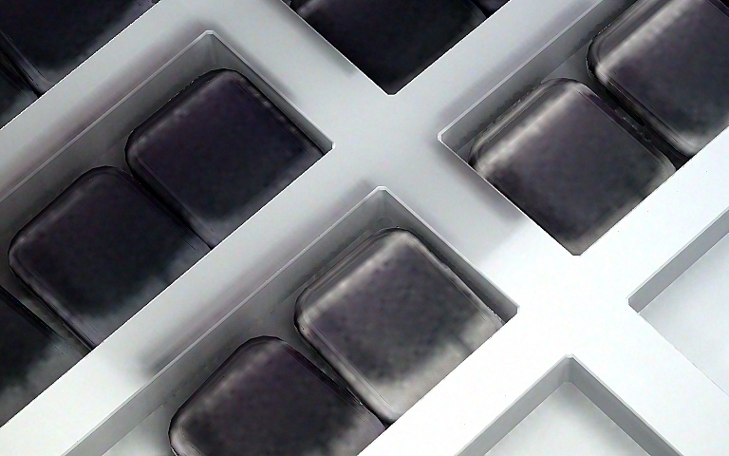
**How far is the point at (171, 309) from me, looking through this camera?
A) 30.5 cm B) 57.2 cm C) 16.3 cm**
B

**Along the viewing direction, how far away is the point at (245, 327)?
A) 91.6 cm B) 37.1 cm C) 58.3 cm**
C

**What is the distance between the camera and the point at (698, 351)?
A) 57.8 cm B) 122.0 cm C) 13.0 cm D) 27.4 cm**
A

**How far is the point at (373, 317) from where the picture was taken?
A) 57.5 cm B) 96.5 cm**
A

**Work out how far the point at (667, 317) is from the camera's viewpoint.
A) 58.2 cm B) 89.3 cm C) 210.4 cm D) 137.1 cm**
A

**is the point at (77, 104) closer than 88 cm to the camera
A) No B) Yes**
B

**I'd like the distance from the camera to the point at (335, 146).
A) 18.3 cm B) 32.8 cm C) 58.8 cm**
C

